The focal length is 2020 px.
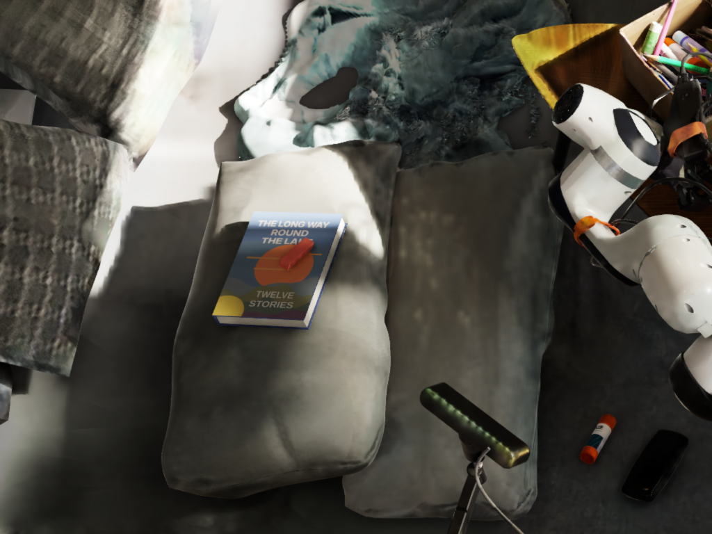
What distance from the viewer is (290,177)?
12.135 feet

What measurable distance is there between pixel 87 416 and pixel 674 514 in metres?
1.107

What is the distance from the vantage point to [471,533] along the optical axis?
3.489 metres

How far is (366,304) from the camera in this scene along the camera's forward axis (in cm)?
348.4

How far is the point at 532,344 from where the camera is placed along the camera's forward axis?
349.4 cm

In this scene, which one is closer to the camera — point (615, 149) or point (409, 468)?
point (615, 149)

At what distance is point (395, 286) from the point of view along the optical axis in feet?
11.839

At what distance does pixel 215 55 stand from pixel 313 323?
3.005 feet

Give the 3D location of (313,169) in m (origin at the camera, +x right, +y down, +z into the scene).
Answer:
(-0.078, -0.179, 3.702)

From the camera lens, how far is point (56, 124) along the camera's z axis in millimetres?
4166

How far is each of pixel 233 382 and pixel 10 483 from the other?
550 millimetres

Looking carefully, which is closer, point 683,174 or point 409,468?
point 683,174

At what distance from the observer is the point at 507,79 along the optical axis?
3950 mm

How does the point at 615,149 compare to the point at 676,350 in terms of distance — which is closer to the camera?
the point at 615,149

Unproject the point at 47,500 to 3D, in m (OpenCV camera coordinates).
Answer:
(-0.561, 0.426, 3.685)

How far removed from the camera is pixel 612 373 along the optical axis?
3653 millimetres

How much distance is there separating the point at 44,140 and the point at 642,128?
1324 millimetres
